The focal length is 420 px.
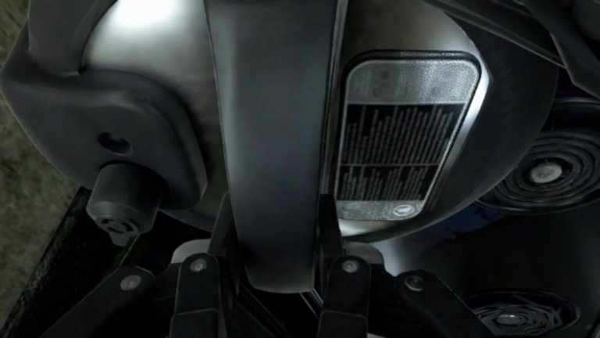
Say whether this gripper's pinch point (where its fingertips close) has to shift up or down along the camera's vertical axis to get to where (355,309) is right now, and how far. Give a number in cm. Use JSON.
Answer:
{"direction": "down", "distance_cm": 2.1}

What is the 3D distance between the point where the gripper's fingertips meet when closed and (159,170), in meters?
0.056

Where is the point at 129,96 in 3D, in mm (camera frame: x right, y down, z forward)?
(-62, -26, 151)

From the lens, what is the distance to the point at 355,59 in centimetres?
14.4

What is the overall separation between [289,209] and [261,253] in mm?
25

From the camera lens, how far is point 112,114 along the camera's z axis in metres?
0.157

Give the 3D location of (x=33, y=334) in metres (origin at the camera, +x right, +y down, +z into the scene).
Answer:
(-0.233, 0.144, 0.366)

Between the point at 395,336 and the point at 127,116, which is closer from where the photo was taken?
the point at 395,336

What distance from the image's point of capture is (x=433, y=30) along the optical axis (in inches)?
5.33

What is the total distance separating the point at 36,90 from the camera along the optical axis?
160 mm

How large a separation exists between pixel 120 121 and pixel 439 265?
0.644 meters

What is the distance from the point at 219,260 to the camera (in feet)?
0.443

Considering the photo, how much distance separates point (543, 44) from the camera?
0.049 m

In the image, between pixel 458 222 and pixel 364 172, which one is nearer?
pixel 364 172

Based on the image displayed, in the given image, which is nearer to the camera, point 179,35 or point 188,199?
point 179,35

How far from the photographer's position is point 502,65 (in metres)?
0.141

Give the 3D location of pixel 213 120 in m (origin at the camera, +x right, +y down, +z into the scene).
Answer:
(-0.035, -0.019, 0.169)

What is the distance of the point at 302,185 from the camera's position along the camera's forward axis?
12.6 cm

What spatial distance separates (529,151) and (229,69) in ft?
1.395

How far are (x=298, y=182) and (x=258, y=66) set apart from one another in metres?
0.036

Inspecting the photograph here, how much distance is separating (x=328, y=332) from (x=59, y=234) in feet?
1.381

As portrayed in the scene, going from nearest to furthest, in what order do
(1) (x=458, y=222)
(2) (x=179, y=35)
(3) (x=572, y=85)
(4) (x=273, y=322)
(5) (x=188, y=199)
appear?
(2) (x=179, y=35) → (5) (x=188, y=199) → (3) (x=572, y=85) → (1) (x=458, y=222) → (4) (x=273, y=322)

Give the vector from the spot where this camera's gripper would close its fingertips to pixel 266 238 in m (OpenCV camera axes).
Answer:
(-0.003, 0.006, -0.032)

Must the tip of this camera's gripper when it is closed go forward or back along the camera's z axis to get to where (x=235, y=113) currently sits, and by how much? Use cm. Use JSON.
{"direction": "back", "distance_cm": 5.5}

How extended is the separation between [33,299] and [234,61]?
0.393 m

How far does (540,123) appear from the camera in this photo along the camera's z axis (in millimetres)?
173

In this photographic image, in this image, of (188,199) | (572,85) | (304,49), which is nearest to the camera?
(304,49)
